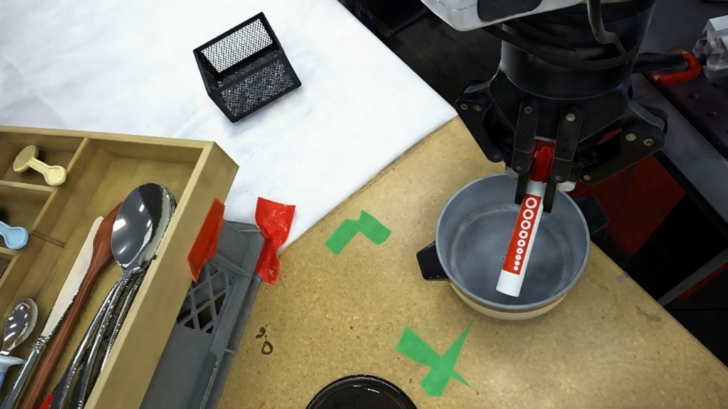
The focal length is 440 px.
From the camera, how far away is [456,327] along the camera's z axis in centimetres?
40.7

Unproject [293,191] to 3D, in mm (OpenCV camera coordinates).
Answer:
(-84, -16, 516)

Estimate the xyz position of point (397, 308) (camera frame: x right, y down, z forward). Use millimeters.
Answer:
(33, 103, 429)

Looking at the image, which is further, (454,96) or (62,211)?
(454,96)

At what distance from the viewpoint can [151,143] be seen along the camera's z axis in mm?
397

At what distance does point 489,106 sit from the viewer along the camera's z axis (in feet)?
1.014

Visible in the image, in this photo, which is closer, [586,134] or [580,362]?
[586,134]

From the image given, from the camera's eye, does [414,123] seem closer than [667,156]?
No

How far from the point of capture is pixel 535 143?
315mm

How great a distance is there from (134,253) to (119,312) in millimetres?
51

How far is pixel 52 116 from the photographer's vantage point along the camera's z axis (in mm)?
660

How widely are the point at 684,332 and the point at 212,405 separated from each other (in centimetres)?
43.0

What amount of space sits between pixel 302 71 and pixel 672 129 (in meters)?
0.447

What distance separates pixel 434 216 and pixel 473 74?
44.25 inches

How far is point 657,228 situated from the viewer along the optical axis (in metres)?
0.614

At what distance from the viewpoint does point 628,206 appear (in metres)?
1.128

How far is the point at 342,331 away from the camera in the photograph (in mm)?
434
